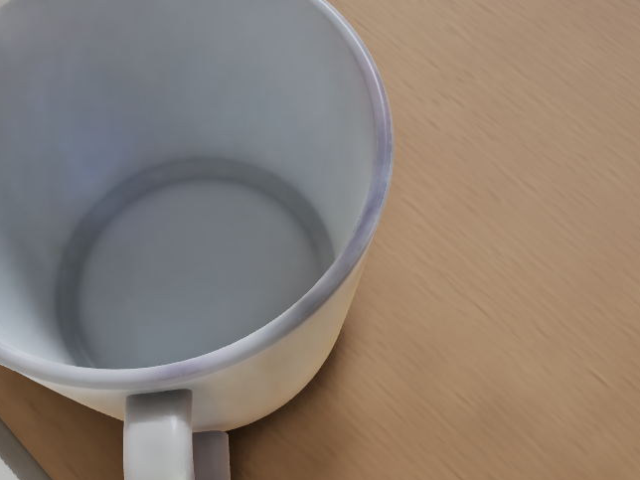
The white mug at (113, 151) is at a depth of 289 mm.
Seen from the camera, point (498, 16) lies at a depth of 330 mm.
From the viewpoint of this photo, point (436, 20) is 330 mm away.
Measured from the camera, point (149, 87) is 276 mm away.
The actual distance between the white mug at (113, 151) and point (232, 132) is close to 33 mm.
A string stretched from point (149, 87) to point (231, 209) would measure 43 mm.
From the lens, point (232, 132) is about 290 mm away.
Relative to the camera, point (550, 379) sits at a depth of 278 mm.
